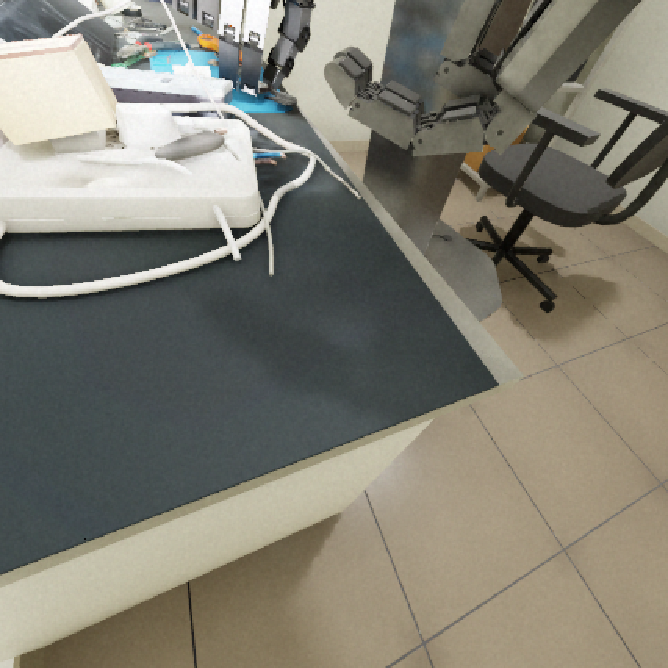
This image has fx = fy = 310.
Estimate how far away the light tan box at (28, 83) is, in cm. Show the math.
Physical size ≈ 8.2 cm
Opposite edges: (21, 40), (39, 140)
Size in the image = √((39 - 21)² + (140 - 40)²) = 102 px
Depth = focal length · physical size / size in the image = 310 · 8.2 / 102 = 24.9 cm
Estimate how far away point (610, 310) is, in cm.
145.9
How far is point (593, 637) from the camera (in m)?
0.727
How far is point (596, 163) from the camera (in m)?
1.278
